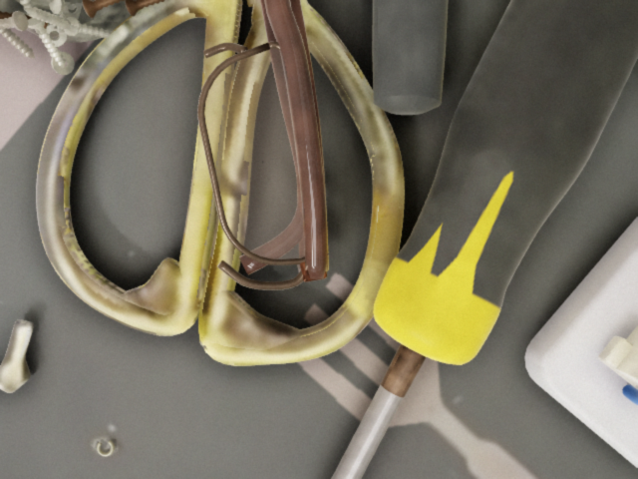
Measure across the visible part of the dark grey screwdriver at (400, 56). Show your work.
Actual span ≈ 2.0 cm
Edge pixels: (372, 56), (444, 57)
Span in pixels = √((444 - 372)² + (57 - 56)²) = 72 px
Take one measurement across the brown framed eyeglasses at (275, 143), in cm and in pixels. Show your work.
Actual span ≈ 3.0 cm
Edge pixels: (205, 153), (321, 138)
Span in pixels = √((321 - 205)² + (153 - 138)²) = 117 px
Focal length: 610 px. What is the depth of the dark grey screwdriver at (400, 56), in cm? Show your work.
Depth = focal length × actual span / span in pixels = 610 × 2.0 / 72 = 16.9 cm
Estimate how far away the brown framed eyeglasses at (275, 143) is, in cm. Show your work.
Depth = focal length × actual span / span in pixels = 610 × 3.0 / 117 = 15.6 cm
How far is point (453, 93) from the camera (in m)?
0.182
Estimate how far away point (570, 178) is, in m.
0.153
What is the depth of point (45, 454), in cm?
18.7
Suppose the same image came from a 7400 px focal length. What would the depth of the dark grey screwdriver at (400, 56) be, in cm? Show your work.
Depth = focal length × actual span / span in pixels = 7400 × 2.0 / 72 = 205.6 cm
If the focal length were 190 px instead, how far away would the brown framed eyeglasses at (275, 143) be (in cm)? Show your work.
Depth = focal length × actual span / span in pixels = 190 × 3.0 / 117 = 4.9 cm
